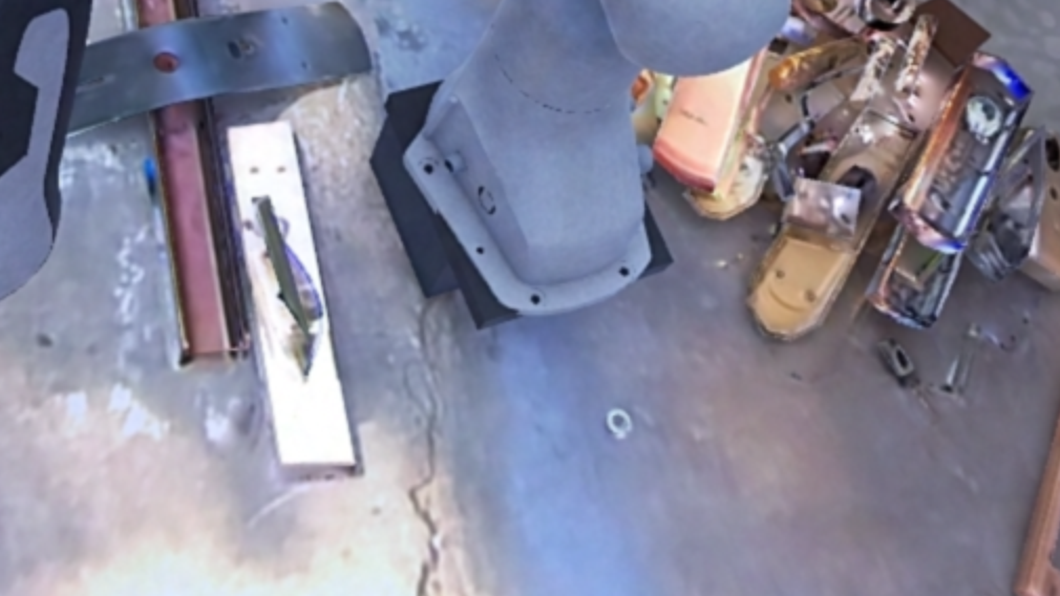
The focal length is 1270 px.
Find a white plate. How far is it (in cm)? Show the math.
Pixel: (271, 271)
Endpoints: (252, 124), (318, 465)
Apparent size = sqrt((318 - 252)**2 + (465 - 124)**2) = 347 px
Physical size ~ 31.4 cm
Distance from the camera = focal length * physical size / apparent size = 1270 * 31.4 / 347 = 114.9 cm
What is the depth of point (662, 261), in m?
1.018
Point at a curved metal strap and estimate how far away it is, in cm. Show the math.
Pixel: (273, 32)
Endpoints: (90, 86), (360, 26)
Apparent size = sqrt((360 - 90)**2 + (86 - 26)**2) = 277 px
Physical size ~ 26.1 cm
Distance from the camera = focal length * physical size / apparent size = 1270 * 26.1 / 277 = 119.7 cm
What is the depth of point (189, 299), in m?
1.080
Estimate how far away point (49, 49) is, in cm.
59.3
